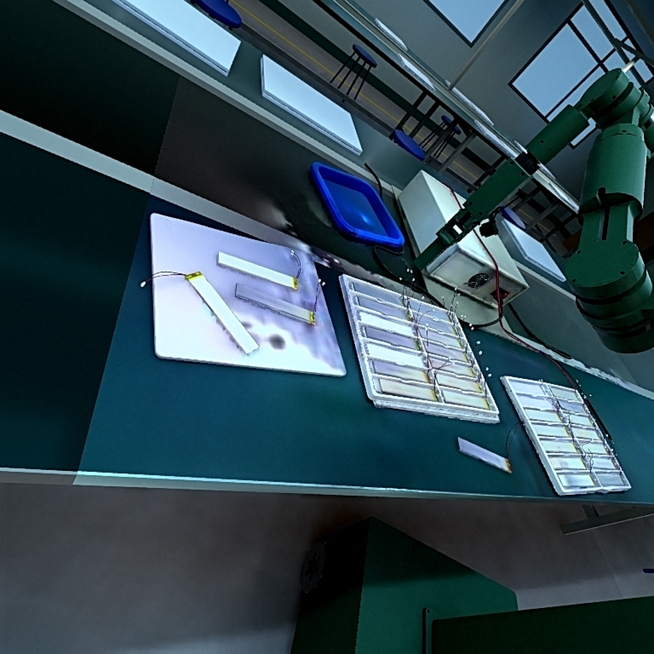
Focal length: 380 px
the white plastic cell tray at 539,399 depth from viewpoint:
86.6 centimeters
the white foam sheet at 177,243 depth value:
51.4 centimeters
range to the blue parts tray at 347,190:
98.5 centimeters
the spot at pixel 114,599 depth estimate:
85.2 centimeters
